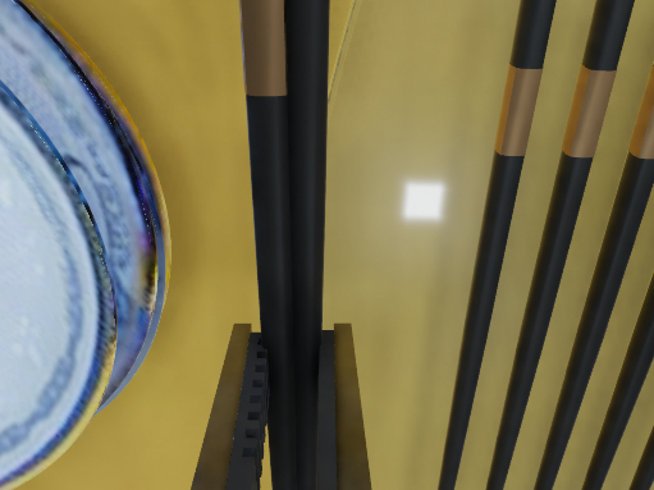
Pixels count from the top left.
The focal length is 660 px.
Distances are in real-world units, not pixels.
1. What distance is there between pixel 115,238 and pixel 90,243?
1.6 cm
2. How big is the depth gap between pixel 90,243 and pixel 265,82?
5.0 cm
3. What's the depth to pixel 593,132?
15.8 cm
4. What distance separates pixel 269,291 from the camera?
12.1 cm
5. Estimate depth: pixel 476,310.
18.6 cm
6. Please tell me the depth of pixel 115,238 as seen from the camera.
16.6 cm
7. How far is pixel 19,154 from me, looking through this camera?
14.3 cm
